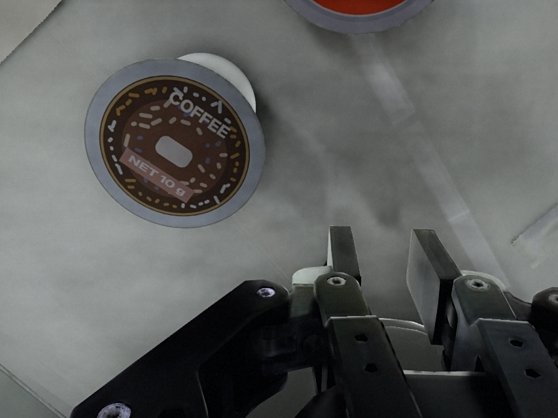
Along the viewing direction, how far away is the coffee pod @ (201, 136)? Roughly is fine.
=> 13 centimeters
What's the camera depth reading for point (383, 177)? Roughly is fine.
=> 19 centimeters
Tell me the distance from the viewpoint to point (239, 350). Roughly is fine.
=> 13 centimeters
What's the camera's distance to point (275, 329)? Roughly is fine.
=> 12 centimeters
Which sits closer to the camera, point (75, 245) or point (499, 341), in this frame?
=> Point (499, 341)
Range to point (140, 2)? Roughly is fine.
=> 16 centimeters
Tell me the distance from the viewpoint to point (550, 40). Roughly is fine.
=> 16 centimeters
